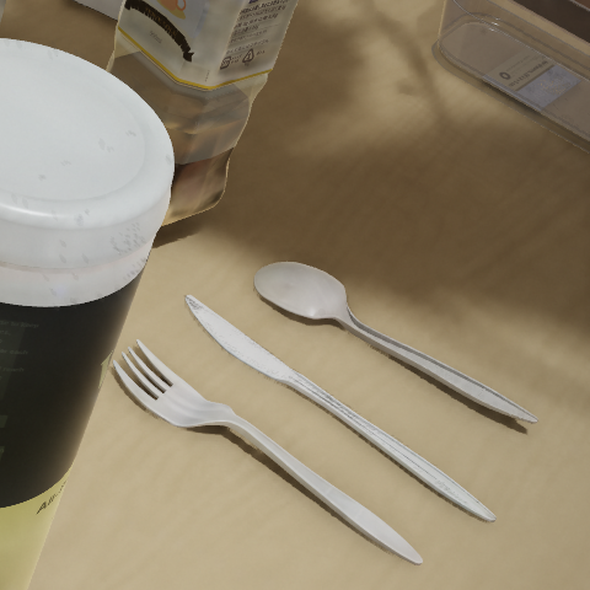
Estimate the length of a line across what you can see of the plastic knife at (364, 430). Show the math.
Physical size ≈ 15.6 cm
Opposite edges: (191, 311), (495, 520)
Apparent size = sqrt((495 - 191)^2 + (520 - 311)^2) = 369 px
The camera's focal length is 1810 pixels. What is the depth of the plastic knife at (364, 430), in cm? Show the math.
Distance from the camera = focal length * physical size / apparent size = 1810 * 15.6 / 369 = 76.5 cm
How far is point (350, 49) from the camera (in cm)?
100.3
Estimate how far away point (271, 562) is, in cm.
69.4
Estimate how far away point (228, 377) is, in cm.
76.8
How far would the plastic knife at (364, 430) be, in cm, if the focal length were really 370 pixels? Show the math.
Distance from the camera = focal length * physical size / apparent size = 370 * 15.6 / 369 = 15.6 cm
